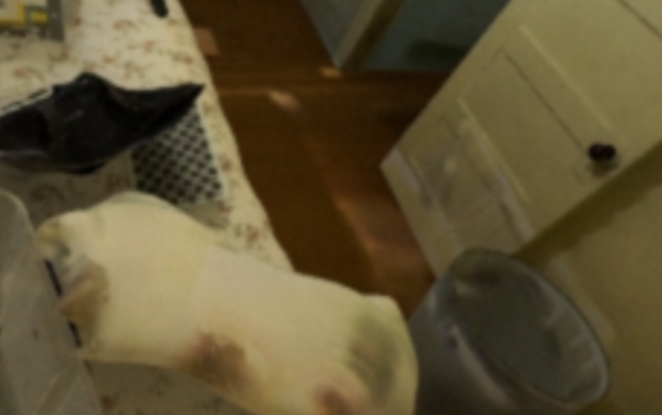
| farther from lens, the grey bin located at (468, 370) or the black bag located at (56, 137) | the grey bin |
| distance from camera to the white pillow located at (213, 311) | 76 cm |
| the spot at (225, 404) depth estimate | 95 cm |
| front-most of the spot at (529, 224), the spot at (47, 111) | the spot at (47, 111) |
| farthest of the spot at (207, 239) and the spot at (242, 332) | the spot at (207, 239) |
| depth at the spot at (654, 85) | 169 cm |
| the spot at (225, 404) to the grey bin located at (468, 370) straight line | 91 cm |
